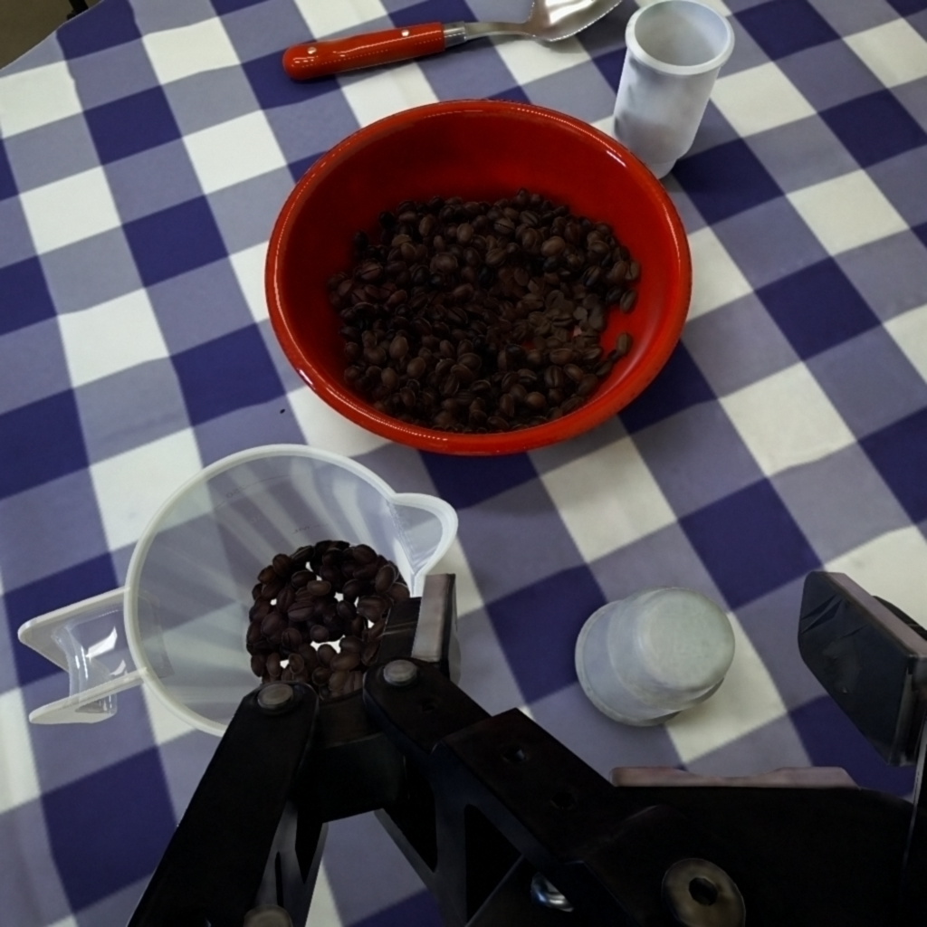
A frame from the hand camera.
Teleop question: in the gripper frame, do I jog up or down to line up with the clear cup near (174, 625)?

You'd move down.

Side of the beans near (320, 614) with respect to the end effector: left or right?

My answer: left.

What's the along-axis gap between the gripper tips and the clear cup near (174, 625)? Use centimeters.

3.9 cm.

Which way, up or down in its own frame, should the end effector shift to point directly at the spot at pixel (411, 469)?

It's down.

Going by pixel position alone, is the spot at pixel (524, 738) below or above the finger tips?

The spot at pixel (524, 738) appears below the finger tips in the 2D image.

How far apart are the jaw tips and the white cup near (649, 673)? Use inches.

Distance is 2.0 in.

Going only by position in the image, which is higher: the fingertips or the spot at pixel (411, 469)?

The spot at pixel (411, 469) is higher in the image.

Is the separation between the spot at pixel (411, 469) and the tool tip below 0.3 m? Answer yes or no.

yes

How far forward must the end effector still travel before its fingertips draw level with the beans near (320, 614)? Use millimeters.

Still 83 mm.

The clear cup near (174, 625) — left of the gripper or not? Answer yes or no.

yes

